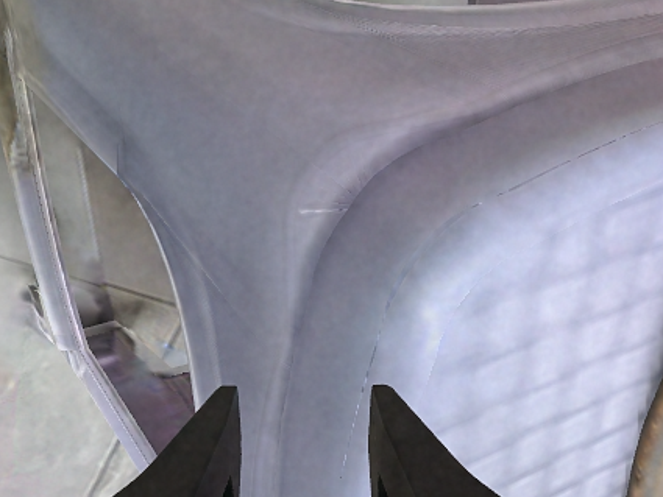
real distance point 144,354 to point 289,179: 46 centimetres
depth at point 448,387: 19 centimetres
farther from lens, point 144,354 or point 568,161: Point 144,354
sensor-to-point 571,5 distance: 26 centimetres
point 439,130 range from camera: 21 centimetres
